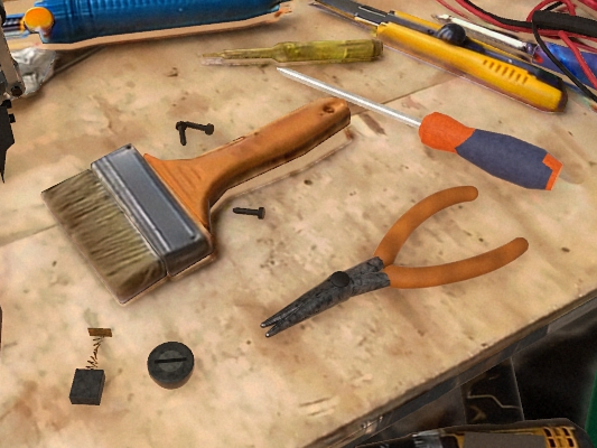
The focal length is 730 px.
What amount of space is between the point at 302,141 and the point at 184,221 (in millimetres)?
95

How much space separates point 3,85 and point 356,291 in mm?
219

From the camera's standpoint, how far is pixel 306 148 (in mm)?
461

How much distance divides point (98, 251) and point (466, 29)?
0.339 m

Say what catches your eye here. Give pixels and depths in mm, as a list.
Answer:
- orange handled pliers [316,299]: 391 mm
- yellow utility knife [483,58]: 534 mm
- wide orange paintbrush [150,205]: 419 mm
- yellow tester screwdriver [277,53]: 534 mm
- grey carbon brush [91,394]: 354 mm
- black brush cap [178,361]: 364 mm

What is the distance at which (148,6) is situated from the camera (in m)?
0.532

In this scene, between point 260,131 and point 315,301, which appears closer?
point 315,301

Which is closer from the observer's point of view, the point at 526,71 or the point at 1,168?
the point at 1,168

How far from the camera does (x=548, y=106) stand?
0.518 meters

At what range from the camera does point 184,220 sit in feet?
1.354

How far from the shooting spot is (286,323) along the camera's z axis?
38.5cm

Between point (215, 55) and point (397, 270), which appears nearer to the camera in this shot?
point (397, 270)

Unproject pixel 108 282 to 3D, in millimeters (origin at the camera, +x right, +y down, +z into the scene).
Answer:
(-103, 32, 395)

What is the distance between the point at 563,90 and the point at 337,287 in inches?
9.54

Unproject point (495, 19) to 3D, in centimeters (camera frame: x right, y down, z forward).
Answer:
(15.4, -16.0, 57.4)

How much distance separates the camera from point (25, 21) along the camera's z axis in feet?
1.655

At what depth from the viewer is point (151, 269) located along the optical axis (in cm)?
39.8

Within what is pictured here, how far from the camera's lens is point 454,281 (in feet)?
1.349
